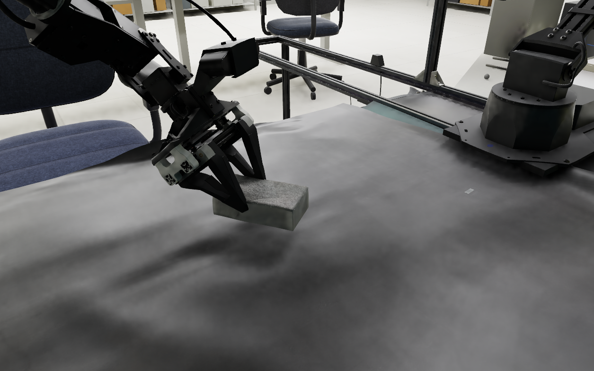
Query: What is the depth value of the white sponge at pixel (263,202) in cm?
Result: about 50.2 centimetres
Query: Where along the depth axis is the surface at (168,310), counting from the camera in cm?
Result: about 43.3 centimetres
Query: Can you tell if the surface at (279,156) is closer to the camera than the surface at (386,115)? Return a boolean.
Result: true
Query: How far into the scene is the surface at (500,83), counting from the camera in cm?
Result: about 72.9 centimetres
Query: Which of the surface at (451,138) and the surface at (244,333) is the camera farther from?
Result: the surface at (451,138)
Query: Depth estimate for the surface at (82,292), please. (in cm)
Result: about 45.4 centimetres
Query: I'm wondering how far the white sponge at pixel (263,202) is from the surface at (500,83). (in cm)
Result: about 48.2 centimetres
